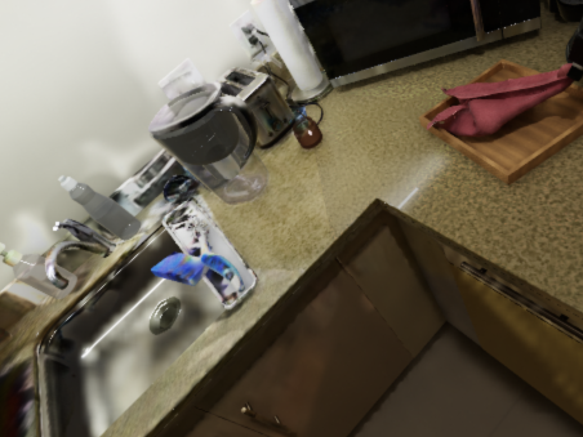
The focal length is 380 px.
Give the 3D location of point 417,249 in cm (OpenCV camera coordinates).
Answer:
(30.8, 7.0, 92.3)

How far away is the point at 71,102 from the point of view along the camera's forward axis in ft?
3.162

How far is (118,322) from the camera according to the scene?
115.7cm

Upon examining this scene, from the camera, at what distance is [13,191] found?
99.0cm

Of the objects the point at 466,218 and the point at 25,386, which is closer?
the point at 466,218

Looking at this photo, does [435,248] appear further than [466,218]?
Yes

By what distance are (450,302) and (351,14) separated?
79.6cm

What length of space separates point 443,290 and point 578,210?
0.513m

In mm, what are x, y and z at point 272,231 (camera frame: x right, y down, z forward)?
(-39, 23, 847)

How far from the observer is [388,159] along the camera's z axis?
80.5 centimetres

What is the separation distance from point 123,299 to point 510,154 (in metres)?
1.067

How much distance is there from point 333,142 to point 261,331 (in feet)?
1.554

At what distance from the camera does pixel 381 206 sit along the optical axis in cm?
78.0

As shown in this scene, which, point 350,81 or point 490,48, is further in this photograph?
point 350,81

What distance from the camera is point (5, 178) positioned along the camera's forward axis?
968 millimetres

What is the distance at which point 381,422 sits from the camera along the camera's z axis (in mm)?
1331

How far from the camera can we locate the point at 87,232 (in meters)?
1.055
